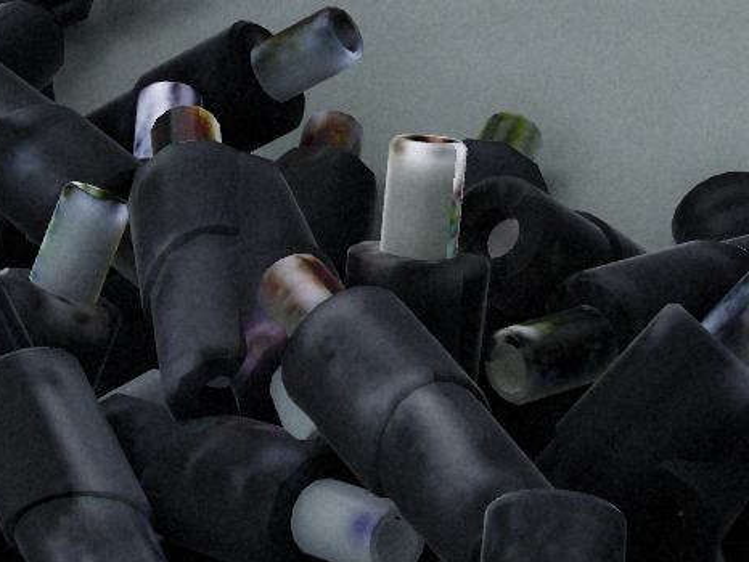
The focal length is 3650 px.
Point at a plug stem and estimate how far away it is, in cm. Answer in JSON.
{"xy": [434, 415], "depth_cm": 41.0}
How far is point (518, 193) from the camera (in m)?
0.44
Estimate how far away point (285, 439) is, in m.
0.43
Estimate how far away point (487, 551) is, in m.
0.38
